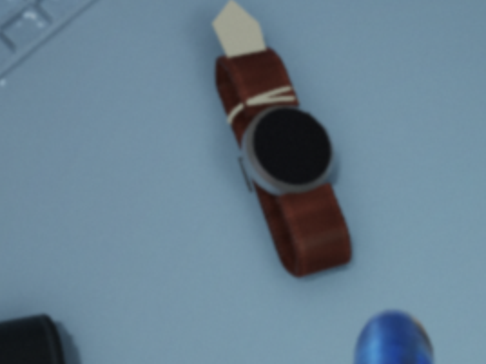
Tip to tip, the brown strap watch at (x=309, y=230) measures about 9 cm.
